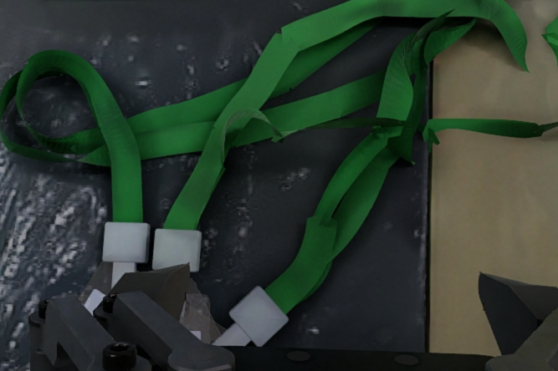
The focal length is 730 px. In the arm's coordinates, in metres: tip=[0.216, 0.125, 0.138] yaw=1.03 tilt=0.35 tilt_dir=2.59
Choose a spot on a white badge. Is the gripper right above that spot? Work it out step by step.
White badge: pixel (249, 322)
Spot straight below the gripper: (318, 278)
Offset right in the picture ~ -0.032 m
Offset up in the picture ~ -0.020 m
Picture right, in the arm's axes = (cos(yaw), sin(yaw)) = (cos(1.03), sin(1.03)) = (0.515, 0.857)
Picture up, in the arm's axes = (-sin(yaw), cos(yaw)) = (-0.857, 0.515)
Move = offset right * picture right + offset up * picture up = -0.032 * (0.515, 0.857) + (-0.020) * (-0.857, 0.515) = (0.001, -0.038) m
New position = tip + move = (0.216, 0.125) + (0.001, -0.038) = (0.217, 0.087) m
Distance to move = sqrt(0.001**2 + (-0.038)**2) = 0.038 m
Lined up (within 0.02 m)? 0.038 >= 0.02, so no
